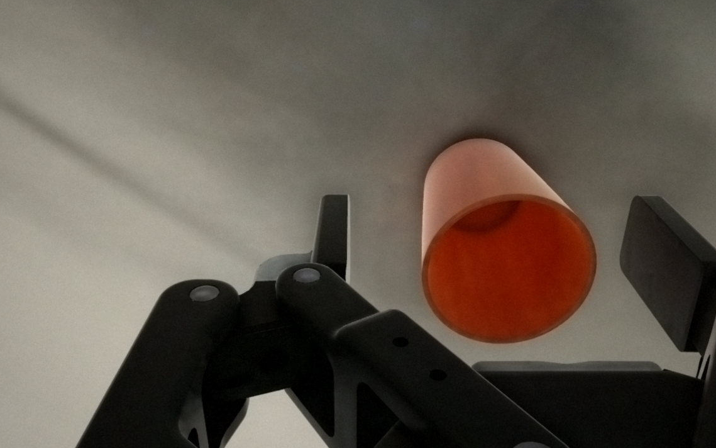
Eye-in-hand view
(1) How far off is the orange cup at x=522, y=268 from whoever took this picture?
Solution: 176 millimeters
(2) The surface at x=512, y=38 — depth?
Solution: 175 millimeters
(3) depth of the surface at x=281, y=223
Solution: 202 millimeters
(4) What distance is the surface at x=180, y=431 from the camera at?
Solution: 85 millimeters
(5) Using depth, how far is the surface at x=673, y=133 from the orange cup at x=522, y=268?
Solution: 63 millimeters
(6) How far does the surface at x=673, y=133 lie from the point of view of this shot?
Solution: 187 millimeters
